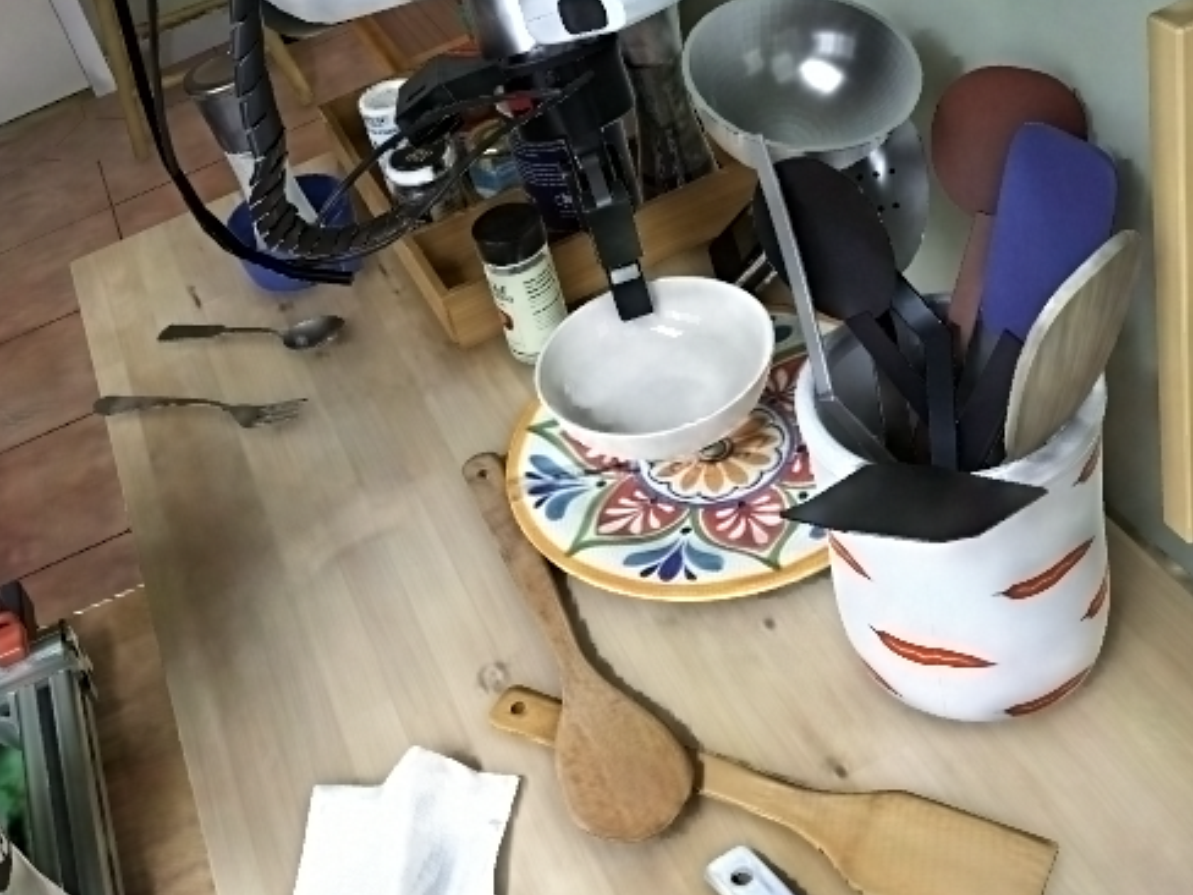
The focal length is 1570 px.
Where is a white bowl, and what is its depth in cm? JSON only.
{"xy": [724, 348], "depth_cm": 97.1}
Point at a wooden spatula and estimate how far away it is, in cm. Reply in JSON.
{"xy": [917, 864], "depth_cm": 74.1}
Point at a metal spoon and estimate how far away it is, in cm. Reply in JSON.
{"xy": [309, 336], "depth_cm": 123.2}
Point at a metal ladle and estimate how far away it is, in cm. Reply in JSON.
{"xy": [837, 57], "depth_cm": 80.3}
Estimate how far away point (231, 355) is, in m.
1.246
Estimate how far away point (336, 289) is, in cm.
127.7
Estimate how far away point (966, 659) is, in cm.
76.2
